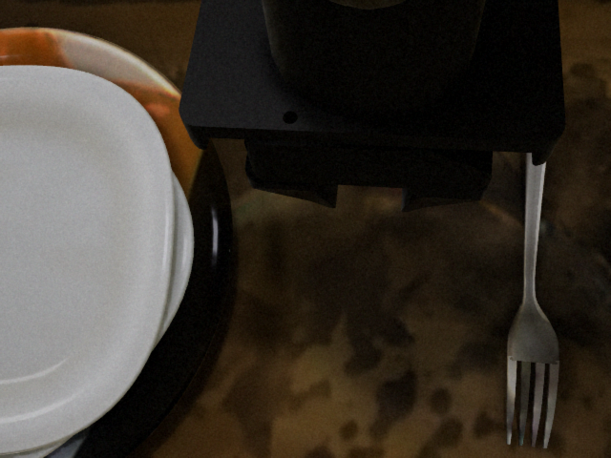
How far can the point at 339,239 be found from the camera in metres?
0.357

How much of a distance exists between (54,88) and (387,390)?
0.244m

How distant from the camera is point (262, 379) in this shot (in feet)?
1.126

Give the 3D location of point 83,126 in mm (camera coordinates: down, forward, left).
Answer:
(-57, 362, 123)

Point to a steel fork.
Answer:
(527, 329)

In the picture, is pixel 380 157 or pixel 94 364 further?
pixel 94 364

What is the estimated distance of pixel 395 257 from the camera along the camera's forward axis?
13.83 inches

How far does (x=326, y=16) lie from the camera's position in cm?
14.0

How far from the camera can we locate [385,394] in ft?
1.098

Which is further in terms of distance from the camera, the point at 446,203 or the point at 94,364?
the point at 94,364

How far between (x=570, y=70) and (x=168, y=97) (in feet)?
0.738

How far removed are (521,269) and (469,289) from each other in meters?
0.029

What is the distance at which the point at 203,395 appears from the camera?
1.130ft

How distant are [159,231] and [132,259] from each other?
0.021 metres

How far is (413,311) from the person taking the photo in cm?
34.3

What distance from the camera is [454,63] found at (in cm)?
16.2

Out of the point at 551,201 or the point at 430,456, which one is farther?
the point at 551,201

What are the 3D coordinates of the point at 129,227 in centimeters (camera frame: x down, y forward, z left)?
(-0.1, 34.5, 9.3)
